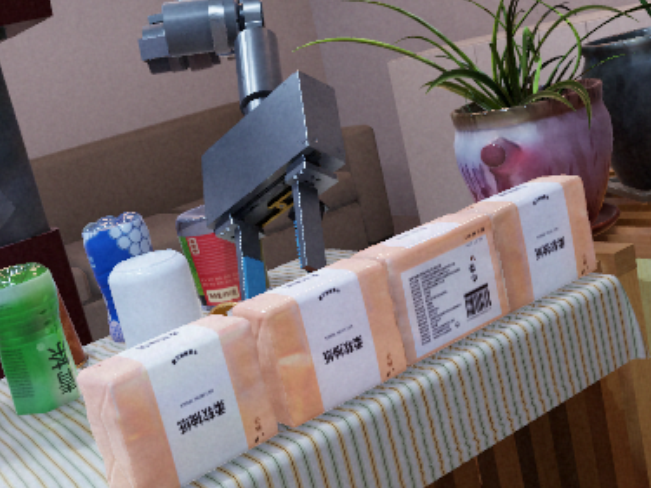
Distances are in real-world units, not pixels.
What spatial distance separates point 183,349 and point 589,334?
1.184 feet

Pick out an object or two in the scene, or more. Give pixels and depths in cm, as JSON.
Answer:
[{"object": "orange tissue pack", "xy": [155, 428], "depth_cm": 52.5}, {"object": "green plastic bottle", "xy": [7, 315], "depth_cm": 70.9}, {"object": "potted plant", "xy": [488, 127], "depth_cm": 94.3}]

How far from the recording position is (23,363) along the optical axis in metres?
0.723

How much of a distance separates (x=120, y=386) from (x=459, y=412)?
26.3 cm

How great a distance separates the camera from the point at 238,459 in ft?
1.857

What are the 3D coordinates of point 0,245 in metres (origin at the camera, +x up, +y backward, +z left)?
(-0.002, -1.039, 0.396)

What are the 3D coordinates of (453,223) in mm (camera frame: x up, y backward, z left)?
(16, -690, -98)

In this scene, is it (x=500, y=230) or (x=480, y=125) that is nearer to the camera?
(x=500, y=230)

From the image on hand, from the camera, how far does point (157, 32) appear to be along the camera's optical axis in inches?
43.20

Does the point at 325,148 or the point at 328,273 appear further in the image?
the point at 325,148

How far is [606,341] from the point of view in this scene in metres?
0.750

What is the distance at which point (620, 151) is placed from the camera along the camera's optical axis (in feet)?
3.531

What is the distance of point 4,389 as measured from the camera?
822 millimetres

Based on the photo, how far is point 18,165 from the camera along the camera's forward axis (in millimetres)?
1049

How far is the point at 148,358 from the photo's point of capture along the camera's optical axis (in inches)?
20.78

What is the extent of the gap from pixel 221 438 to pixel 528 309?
0.957 ft

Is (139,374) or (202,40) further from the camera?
(202,40)

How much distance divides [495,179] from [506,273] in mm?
259
